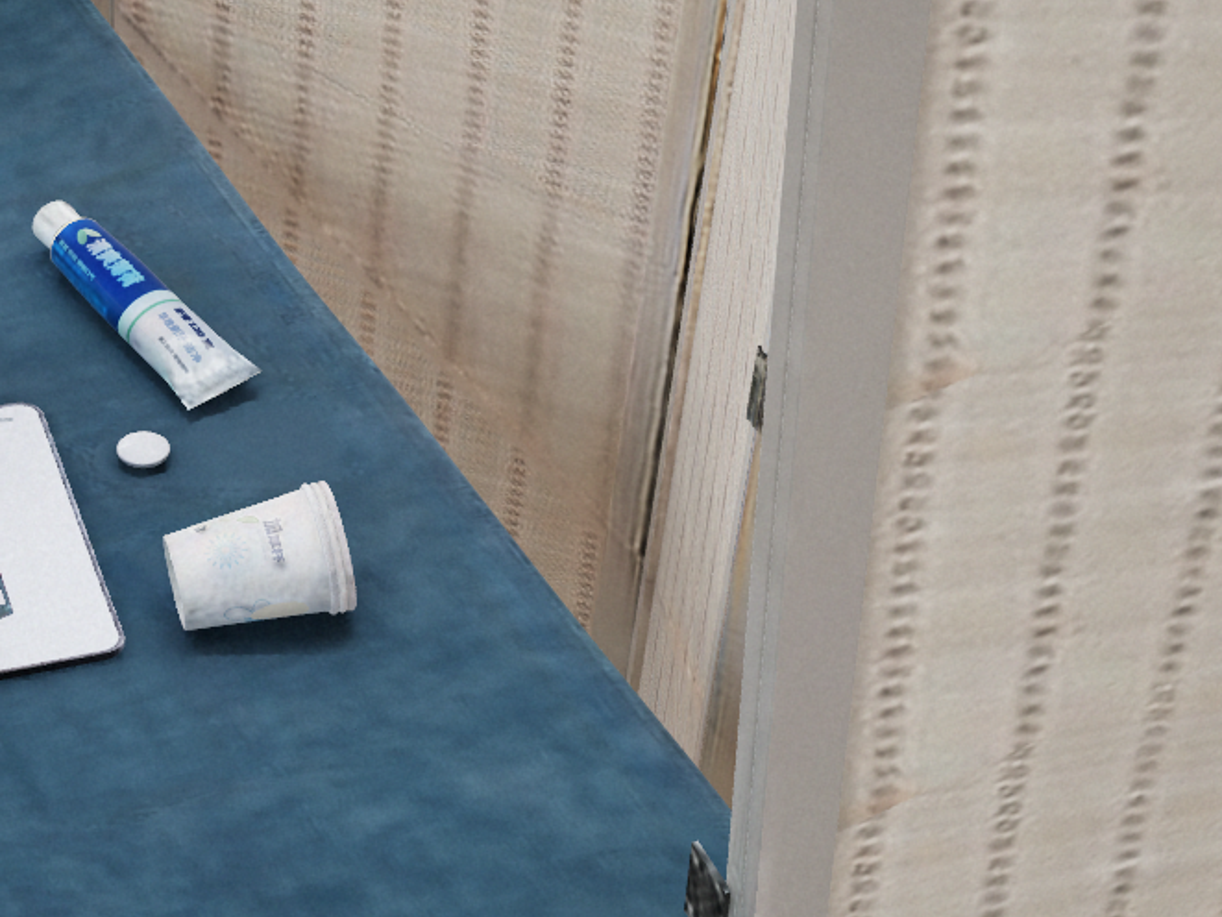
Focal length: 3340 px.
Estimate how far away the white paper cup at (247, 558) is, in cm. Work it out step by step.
Real size ≈ 6.0 cm
Edges: (236, 510), (263, 619)
Size in pixels = √((263 − 236)² + (619 − 510)²) = 112 px
Distance = focal length × real size / size in pixels = 3340 × 6.0 / 112 = 178.9 cm
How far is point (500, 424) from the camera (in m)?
2.472
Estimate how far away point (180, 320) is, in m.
1.948
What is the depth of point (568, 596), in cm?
255.0
